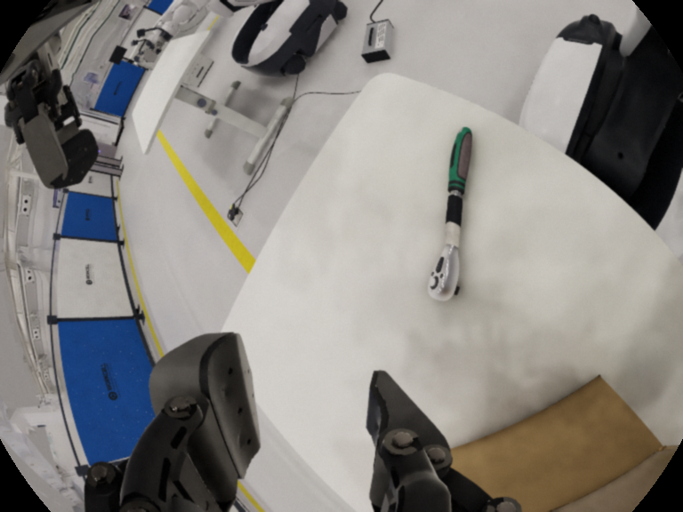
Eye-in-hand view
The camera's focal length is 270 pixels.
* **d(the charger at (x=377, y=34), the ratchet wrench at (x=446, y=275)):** 132 centimeters
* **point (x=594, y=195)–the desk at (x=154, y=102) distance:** 156 centimeters
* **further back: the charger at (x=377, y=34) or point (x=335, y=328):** the charger at (x=377, y=34)
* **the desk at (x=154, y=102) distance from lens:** 93 centimeters
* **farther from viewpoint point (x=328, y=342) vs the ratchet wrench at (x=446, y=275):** point (x=328, y=342)
